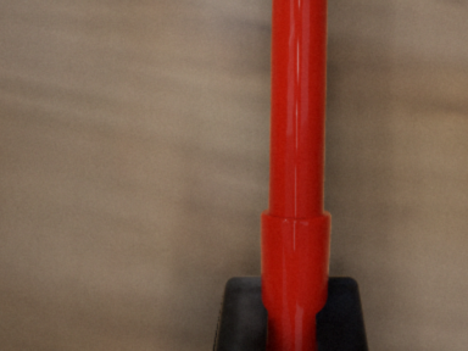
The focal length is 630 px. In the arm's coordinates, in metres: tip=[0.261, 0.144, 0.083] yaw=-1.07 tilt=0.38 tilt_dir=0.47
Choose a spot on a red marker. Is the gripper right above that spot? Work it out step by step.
Red marker: at (308, 31)
Going straight down, the gripper lands at: (291, 295)
Gap right in the picture ~ 0.002 m
Gap up in the picture ~ 0.046 m
Picture right, in the arm's axes = (cos(yaw), sin(yaw)) = (cos(-1.07), sin(-1.07)) = (0.480, -0.877)
Picture up, in the arm's axes = (-sin(yaw), cos(yaw)) = (0.877, 0.480)
Move = gap right * picture right + gap up * picture up = 0.002 * (0.480, -0.877) + 0.046 * (0.877, 0.480) = (0.041, 0.020) m
New position = tip + move = (0.261, 0.144) + (0.041, 0.020) = (0.302, 0.164) m
Distance to move = sqrt(0.041**2 + 0.020**2) = 0.046 m
Lined up (within 0.02 m)? 0.046 >= 0.02, so no
